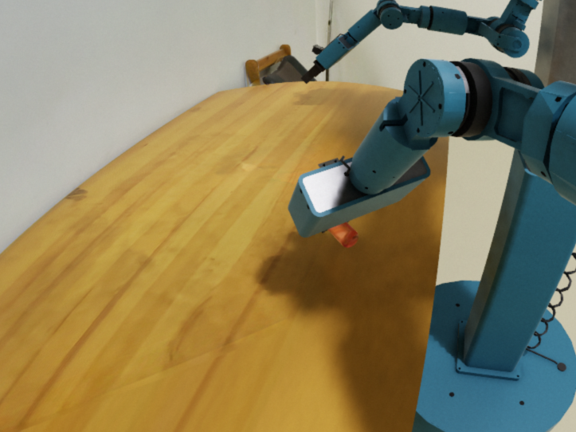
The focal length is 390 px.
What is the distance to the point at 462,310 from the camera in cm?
101.3

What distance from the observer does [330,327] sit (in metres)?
0.44

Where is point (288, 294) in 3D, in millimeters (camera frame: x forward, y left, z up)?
(492, 0, -101)

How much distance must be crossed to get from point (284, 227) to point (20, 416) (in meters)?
0.48

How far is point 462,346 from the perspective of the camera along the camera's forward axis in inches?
35.30

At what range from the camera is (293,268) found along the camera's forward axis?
53.4cm

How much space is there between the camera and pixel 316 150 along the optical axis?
851mm

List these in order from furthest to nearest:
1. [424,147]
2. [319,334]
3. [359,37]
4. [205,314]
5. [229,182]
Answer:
1. [359,37]
2. [229,182]
3. [205,314]
4. [319,334]
5. [424,147]

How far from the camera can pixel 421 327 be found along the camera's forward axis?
0.42 metres

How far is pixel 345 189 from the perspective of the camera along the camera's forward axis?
375 mm

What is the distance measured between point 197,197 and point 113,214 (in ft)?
0.58

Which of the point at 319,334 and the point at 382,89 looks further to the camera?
the point at 382,89

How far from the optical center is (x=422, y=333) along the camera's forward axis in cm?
41.4

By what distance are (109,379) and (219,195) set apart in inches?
15.96

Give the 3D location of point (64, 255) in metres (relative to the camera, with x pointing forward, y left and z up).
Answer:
(0.621, 0.409, -0.062)

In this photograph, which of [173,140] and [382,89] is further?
[382,89]

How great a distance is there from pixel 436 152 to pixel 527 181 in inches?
10.67
